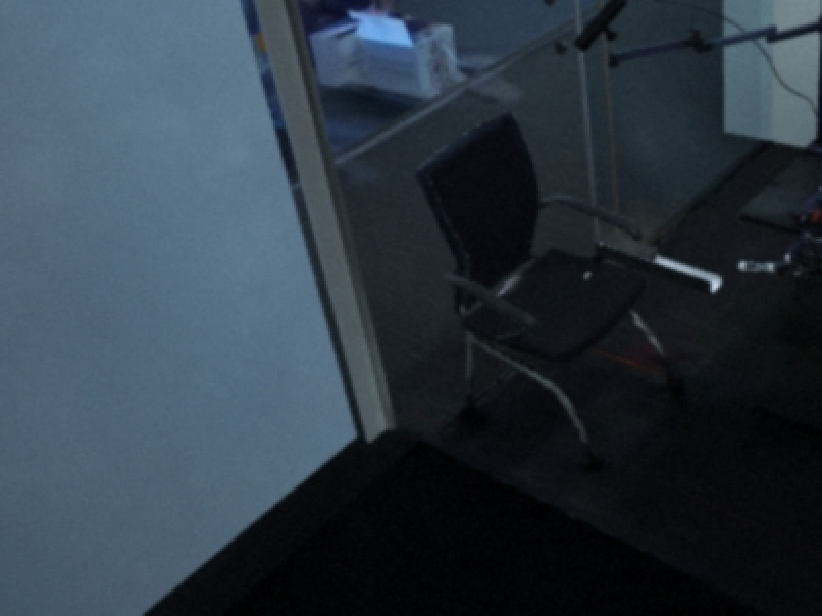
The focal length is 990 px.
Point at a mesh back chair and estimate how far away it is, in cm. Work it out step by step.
Location: (492, 192)
Endpoints: (491, 118), (593, 471)
Size in the image = sqrt((593 - 491)^2 + (471 - 118)^2) = 367 px
Actual size: about 112.5 cm
Distance from the camera = focal length * actual size / size in the image = 990 * 112.5 / 367 = 303.5 cm
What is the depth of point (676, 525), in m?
2.802
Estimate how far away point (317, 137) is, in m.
2.732
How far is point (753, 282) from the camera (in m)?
3.752
